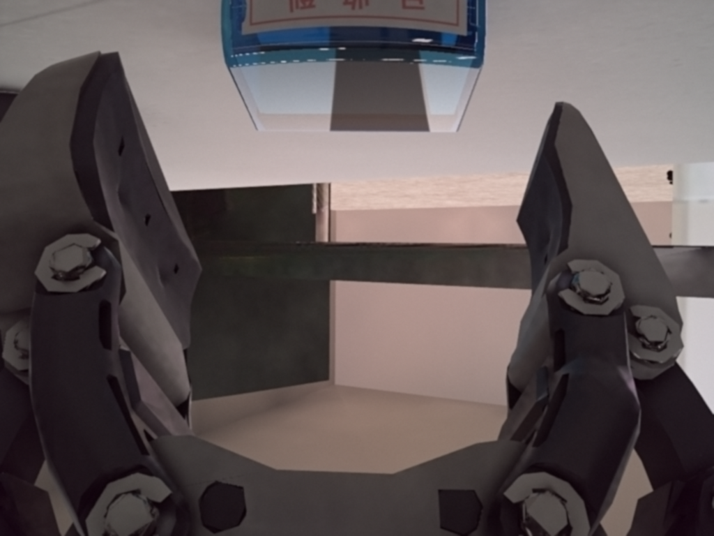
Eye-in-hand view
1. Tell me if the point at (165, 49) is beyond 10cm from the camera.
Yes
